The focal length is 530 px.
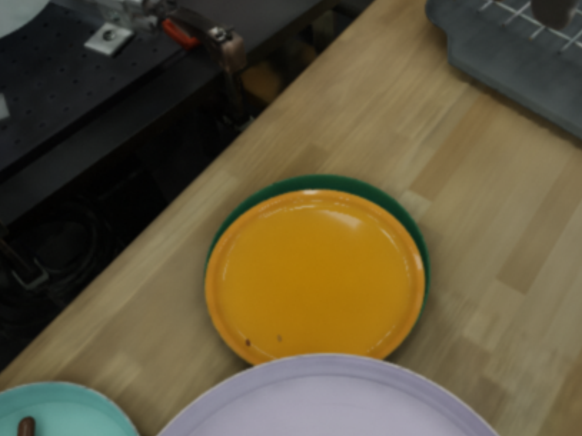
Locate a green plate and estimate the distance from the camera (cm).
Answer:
[266,193], 47.9 cm

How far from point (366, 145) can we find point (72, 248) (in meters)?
1.003

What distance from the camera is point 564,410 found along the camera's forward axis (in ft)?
1.215

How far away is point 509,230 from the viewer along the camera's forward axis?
1.478 feet

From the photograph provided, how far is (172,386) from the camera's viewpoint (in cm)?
41.4

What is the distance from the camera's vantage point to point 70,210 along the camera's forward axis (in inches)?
22.42

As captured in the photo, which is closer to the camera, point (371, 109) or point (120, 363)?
point (120, 363)

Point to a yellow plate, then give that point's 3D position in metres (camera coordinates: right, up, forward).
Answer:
(328, 240), at (0.032, -0.020, 0.455)

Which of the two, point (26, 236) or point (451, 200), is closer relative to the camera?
point (451, 200)

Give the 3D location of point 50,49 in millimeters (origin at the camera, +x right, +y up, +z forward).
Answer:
(-245, 172, 555)

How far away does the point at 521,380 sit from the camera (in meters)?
0.385

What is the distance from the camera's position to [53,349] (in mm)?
442

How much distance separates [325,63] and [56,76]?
0.274m

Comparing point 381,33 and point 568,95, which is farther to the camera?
point 381,33

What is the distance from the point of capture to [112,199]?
639 millimetres

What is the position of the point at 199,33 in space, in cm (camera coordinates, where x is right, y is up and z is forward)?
(-8.5, 17.2, 50.0)

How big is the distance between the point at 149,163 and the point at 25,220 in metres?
0.949

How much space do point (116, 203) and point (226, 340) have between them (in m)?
0.319

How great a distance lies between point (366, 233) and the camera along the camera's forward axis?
456 millimetres
